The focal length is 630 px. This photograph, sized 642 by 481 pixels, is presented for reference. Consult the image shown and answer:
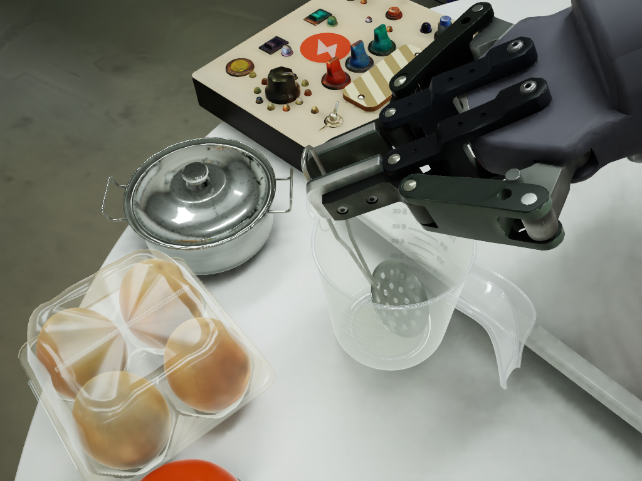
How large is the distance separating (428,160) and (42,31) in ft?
6.570

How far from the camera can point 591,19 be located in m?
0.217

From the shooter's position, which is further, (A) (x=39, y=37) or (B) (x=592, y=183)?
(A) (x=39, y=37)

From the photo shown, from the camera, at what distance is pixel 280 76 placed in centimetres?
46.9

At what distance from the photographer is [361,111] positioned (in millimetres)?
467

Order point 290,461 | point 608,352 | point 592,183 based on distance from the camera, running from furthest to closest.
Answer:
point 592,183 → point 608,352 → point 290,461

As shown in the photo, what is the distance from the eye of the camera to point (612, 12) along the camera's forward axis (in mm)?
213

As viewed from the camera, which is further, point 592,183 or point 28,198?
point 28,198

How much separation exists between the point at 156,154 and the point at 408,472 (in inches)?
10.30

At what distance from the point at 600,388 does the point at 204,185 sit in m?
0.255

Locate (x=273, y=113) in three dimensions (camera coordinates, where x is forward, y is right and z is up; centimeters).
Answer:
(47.0, -3.5, 9.4)

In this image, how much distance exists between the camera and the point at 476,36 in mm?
288

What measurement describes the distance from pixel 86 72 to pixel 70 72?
0.047 metres

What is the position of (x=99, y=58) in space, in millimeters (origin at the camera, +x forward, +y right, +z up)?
(1835, -640, 526)

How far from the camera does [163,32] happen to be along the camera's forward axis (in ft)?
6.242

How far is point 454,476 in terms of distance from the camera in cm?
32.8

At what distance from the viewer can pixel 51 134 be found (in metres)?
1.635
